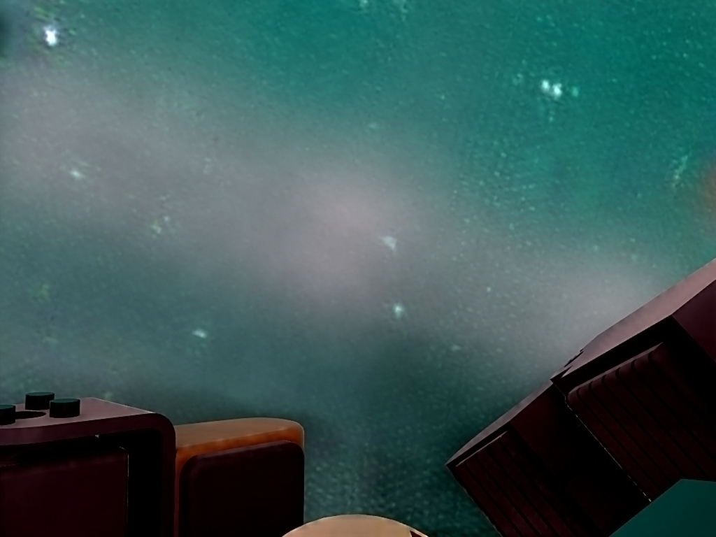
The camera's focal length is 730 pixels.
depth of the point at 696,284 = 7.9 cm
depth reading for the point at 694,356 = 7.3 cm
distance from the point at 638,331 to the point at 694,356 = 0.8 cm
